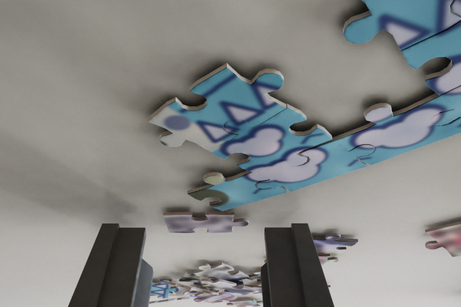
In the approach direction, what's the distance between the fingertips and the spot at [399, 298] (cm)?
6.3

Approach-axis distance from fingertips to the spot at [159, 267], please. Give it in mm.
30

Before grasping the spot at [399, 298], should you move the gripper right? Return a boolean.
true

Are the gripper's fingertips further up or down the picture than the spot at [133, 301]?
up

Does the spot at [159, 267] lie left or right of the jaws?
left

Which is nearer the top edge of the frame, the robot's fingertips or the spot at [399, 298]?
the robot's fingertips

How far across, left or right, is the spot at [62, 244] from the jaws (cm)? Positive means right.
-5.2

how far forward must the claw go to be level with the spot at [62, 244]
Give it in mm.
17

